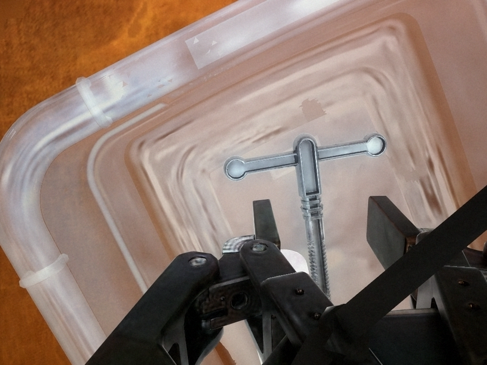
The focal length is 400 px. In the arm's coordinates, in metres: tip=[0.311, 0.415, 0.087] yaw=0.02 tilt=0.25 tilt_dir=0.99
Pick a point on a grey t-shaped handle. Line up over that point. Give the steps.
Grey t-shaped handle: pixel (305, 163)
Spot straight below the gripper: (260, 180)
Error right in the image ≈ 0.031 m
Error up in the image ≈ 0.011 m
Image right, in the arm's axes = (cos(yaw), sin(yaw)) = (cos(0.02), sin(0.02)) = (1.000, 0.020)
Image up, in the arm's axes = (-sin(yaw), cos(yaw)) = (-0.020, 1.000)
Move = error right * image right + error up * image up = 0.031 * (1.000, 0.020) + 0.011 * (-0.020, 1.000) = (0.031, 0.012) m
Goal = tip + move = (0.311, 0.415) + (0.031, 0.012) = (0.342, 0.427) m
Length of the move = sqrt(0.031^2 + 0.012^2) = 0.033 m
Lined up already (within 0.02 m)? 0.033 >= 0.02, so no
